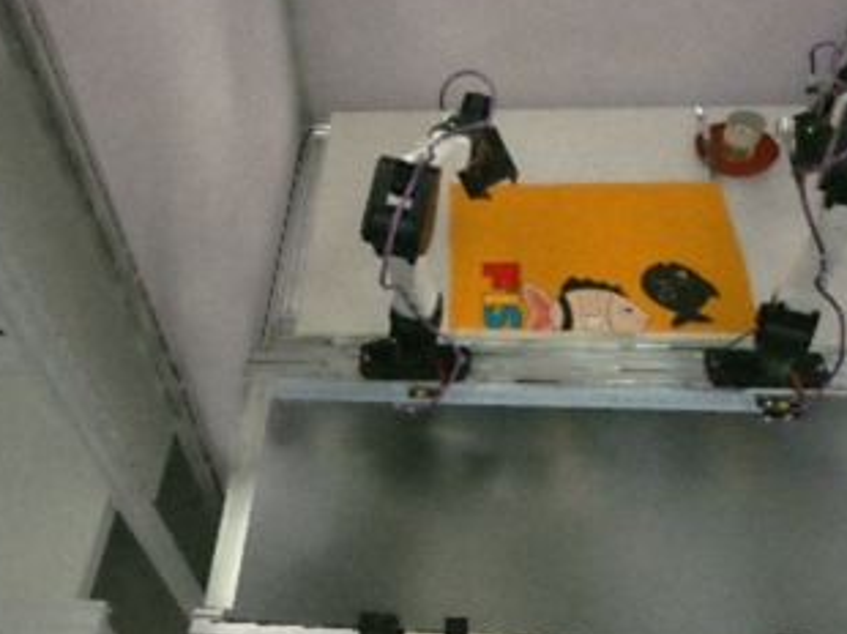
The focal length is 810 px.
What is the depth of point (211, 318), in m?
1.27
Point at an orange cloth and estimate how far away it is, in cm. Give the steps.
Location: (627, 263)
Edge pixels: (450, 256), (743, 256)
Span in pixels = 743 - 450 = 293 px
Physical span ≈ 57.1 cm
Distance from the camera = focal length × physical span / span in pixels = 810 × 57.1 / 293 = 157.9 cm
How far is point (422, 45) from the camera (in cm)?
184.0
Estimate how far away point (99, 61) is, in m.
0.83
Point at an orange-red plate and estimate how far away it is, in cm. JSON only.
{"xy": [766, 146], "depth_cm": 177.7}
